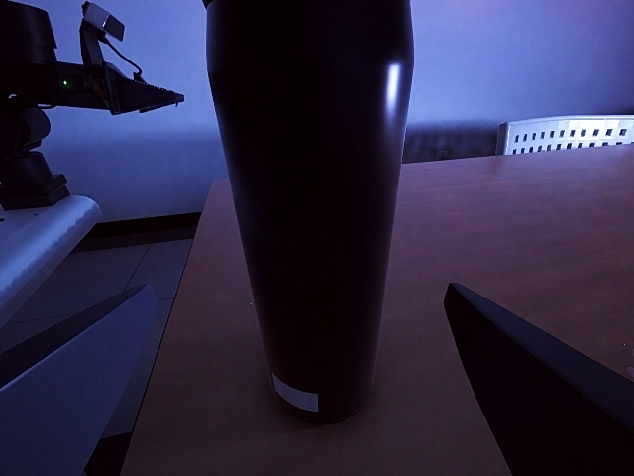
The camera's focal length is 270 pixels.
As the crow flies, point (502,206) to the black insulated cup at pixel (301,203) is 40.6 centimetres.
In this photo, of the black insulated cup at pixel (301,203) and point (51,78), the one closer to the camera is the black insulated cup at pixel (301,203).
Along the camera's viewing axis, point (95,212) is 47.1 centimetres out.
Point (514,354) has a depth from the camera of 5.6 centimetres.
Point (324,452) is at a depth of 13.7 centimetres.
